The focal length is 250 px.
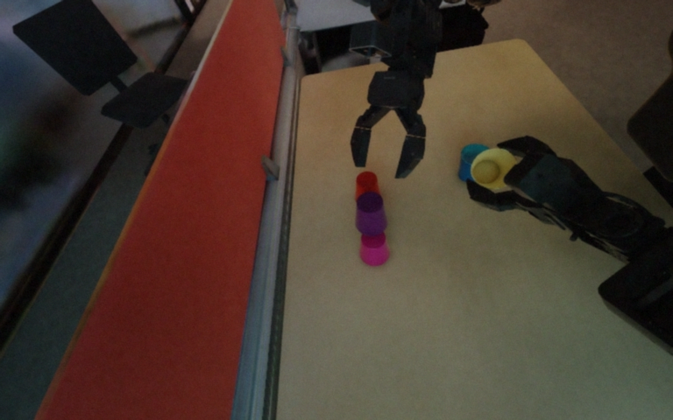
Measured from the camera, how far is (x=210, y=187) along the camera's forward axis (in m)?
0.453

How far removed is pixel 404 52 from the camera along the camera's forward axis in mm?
369

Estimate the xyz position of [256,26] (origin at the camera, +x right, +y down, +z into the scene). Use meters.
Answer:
(-0.248, -0.567, 0.775)

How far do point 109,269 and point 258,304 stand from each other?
332 mm

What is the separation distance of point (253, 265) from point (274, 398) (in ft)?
0.932

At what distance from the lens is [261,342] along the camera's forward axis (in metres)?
0.519

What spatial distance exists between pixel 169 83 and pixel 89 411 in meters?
2.075

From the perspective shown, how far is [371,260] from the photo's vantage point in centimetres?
59.3

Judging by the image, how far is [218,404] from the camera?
0.409 meters

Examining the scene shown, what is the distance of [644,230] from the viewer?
243 mm

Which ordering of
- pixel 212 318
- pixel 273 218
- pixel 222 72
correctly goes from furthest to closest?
pixel 273 218 > pixel 222 72 > pixel 212 318

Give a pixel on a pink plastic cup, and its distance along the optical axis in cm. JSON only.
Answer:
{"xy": [372, 251], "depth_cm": 55.9}

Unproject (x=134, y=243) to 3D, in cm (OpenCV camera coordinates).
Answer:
(-23.7, 4.0, 29.4)

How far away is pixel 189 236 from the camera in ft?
1.267

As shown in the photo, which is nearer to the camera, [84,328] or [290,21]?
[84,328]

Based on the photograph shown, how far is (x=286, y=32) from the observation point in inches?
48.51

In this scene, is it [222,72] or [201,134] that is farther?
[222,72]

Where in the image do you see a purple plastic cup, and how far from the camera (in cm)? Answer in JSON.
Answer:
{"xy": [376, 222], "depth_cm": 52.9}

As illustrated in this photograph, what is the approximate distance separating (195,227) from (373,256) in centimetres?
36.6
